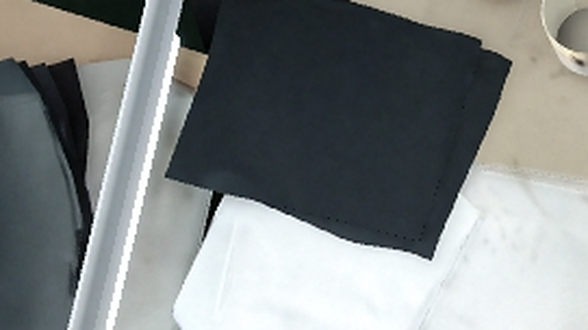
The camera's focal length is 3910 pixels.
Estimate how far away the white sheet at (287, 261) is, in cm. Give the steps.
Real span ≈ 30.5 cm
Edge pixels: (193, 261), (453, 261)
Apparent span = 453 - 193 = 260 px
Distance = focal length · real span / apparent span = 3910 · 30.5 / 260 = 458.7 cm
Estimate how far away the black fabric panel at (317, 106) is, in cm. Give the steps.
Real span ≈ 31.4 cm
Edge pixels: (202, 73), (451, 145)
Apparent span = √((451 - 202)² + (145 - 73)²) = 259 px
Distance = focal length · real span / apparent span = 3910 · 31.4 / 259 = 474.0 cm
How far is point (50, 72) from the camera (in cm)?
481.1
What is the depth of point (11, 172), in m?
4.693
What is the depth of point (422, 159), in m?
4.596
